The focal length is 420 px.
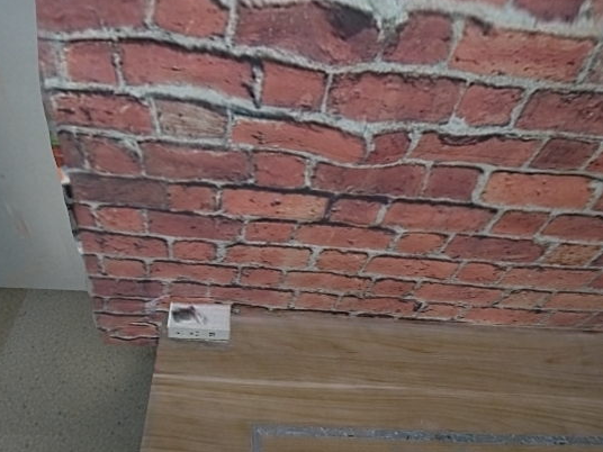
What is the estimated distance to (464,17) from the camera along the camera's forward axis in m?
0.633

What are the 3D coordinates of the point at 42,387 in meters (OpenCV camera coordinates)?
(-1.092, 0.678, 1.516)

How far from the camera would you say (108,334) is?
1.021m

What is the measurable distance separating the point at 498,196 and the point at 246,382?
58.7 cm

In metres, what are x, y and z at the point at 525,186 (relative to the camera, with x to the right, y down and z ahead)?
(0.366, -0.061, 0.811)

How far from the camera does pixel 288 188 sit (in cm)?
75.3

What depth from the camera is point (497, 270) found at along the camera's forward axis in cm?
94.4

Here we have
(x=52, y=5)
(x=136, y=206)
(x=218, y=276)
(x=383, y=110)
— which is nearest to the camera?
(x=52, y=5)

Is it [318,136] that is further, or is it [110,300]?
[110,300]

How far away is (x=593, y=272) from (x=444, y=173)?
1.462ft

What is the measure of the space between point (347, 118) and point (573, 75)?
310mm

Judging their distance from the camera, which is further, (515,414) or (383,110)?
(515,414)

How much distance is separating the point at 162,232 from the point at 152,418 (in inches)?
14.59

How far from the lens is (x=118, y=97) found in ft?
2.074

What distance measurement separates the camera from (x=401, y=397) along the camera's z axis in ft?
2.943

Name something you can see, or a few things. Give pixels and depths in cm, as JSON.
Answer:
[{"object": "white box", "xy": [216, 317], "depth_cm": 89.3}]

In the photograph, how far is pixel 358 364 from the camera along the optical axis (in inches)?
36.73

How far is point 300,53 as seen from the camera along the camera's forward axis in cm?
62.2
